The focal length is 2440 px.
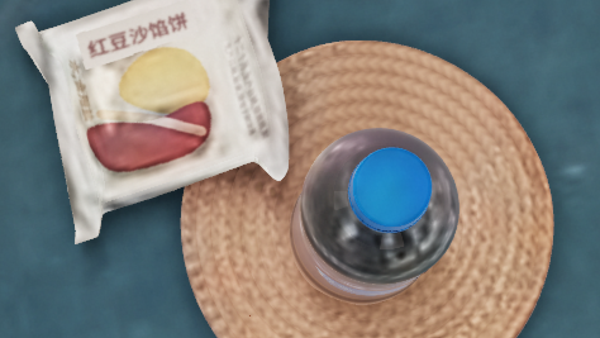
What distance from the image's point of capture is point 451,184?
906 millimetres

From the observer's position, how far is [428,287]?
1025 millimetres

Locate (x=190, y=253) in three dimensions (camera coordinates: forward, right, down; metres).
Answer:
(1.022, -0.046, 0.035)

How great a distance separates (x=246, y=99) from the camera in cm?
101.0

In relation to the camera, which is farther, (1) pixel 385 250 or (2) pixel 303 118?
(2) pixel 303 118

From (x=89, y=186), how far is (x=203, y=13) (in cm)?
8.6

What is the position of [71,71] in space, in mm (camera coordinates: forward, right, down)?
(1014, -95, -40)

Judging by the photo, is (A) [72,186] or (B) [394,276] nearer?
(B) [394,276]

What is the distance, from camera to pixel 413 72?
40.87 inches

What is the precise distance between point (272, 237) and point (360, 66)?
8.2 centimetres

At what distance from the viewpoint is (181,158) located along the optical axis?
1007 millimetres

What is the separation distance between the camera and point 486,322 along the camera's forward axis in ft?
3.363

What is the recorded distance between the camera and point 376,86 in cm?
103.7

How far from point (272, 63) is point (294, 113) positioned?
0.077 ft

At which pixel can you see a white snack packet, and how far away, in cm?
[128,127], 100.6 cm

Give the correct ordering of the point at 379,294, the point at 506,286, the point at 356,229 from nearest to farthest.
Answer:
the point at 356,229, the point at 379,294, the point at 506,286

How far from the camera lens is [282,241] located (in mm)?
1025
